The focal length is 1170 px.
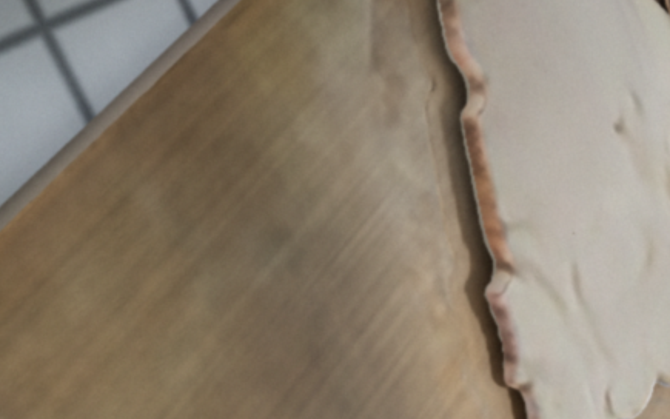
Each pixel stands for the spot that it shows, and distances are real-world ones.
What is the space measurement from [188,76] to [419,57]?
0.07 meters

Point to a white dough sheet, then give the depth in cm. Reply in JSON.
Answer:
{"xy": [641, 213], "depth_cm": 35.3}

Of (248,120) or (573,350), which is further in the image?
(573,350)

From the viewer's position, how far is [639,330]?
349 millimetres

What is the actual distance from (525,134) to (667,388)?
3.87 inches

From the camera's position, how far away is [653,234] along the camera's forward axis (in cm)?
35.7

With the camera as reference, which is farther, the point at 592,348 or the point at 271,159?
the point at 592,348

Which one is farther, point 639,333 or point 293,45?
point 639,333

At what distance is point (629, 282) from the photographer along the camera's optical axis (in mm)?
347

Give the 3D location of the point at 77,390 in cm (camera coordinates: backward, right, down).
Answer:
(-24.2, -5.4, 3.8)

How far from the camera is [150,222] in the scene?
257 millimetres

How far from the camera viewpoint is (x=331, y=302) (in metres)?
0.29

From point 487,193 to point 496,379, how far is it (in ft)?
0.17

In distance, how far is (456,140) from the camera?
317 millimetres

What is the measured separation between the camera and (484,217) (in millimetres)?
315

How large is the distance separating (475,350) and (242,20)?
108mm

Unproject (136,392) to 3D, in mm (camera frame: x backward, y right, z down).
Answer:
(-250, -43, 39)

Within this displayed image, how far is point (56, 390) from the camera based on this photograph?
9.41 inches
